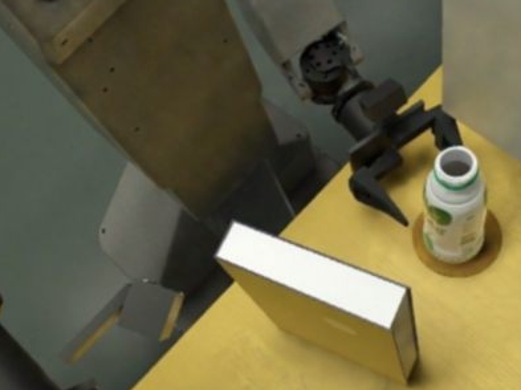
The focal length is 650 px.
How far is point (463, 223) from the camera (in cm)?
65.1
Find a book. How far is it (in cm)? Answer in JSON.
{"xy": [334, 297], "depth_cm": 51.4}
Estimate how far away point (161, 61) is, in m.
0.661
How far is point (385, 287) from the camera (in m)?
0.506
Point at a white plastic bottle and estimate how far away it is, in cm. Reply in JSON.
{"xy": [454, 196], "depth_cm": 61.7}
